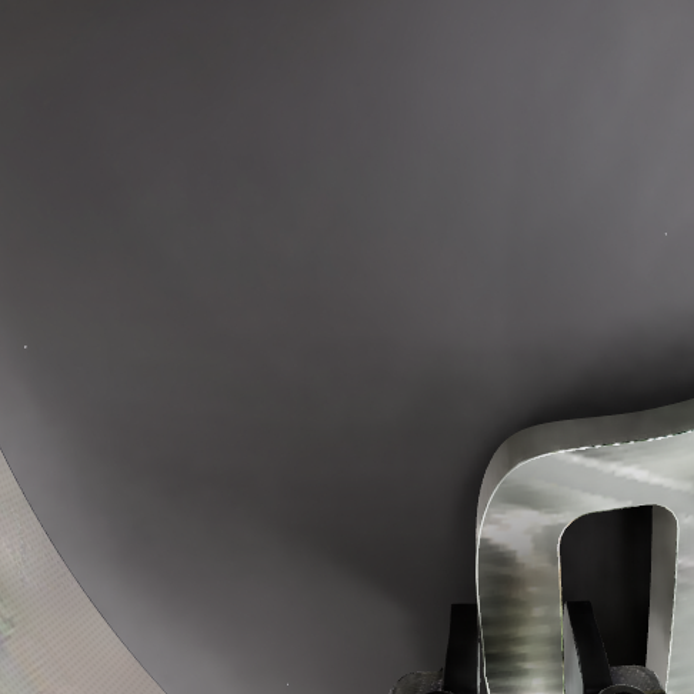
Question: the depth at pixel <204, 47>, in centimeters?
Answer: 14.2 centimeters.

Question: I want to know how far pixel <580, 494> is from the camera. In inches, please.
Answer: 4.2 inches.

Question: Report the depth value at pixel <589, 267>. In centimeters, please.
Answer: 12.3 centimeters.

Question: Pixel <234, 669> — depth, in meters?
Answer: 0.181 meters.

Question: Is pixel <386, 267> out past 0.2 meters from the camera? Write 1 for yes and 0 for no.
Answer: 0

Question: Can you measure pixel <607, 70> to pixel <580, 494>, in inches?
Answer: 4.2 inches.

